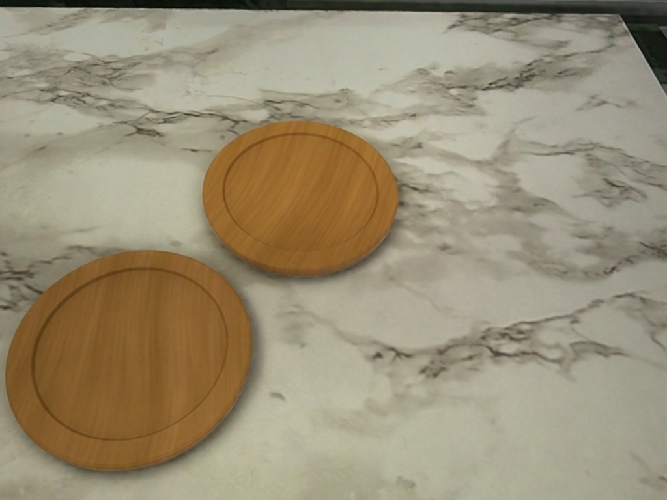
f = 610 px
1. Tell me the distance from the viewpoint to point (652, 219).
11.3 inches.
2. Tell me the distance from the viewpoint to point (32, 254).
10.0 inches.
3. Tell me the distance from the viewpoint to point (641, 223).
11.3 inches.
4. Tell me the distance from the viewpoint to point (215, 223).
10.2 inches.
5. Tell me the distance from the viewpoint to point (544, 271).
10.5 inches.
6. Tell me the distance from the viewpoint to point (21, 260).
9.9 inches.
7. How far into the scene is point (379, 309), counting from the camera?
9.8 inches.
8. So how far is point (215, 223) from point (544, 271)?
5.6 inches.
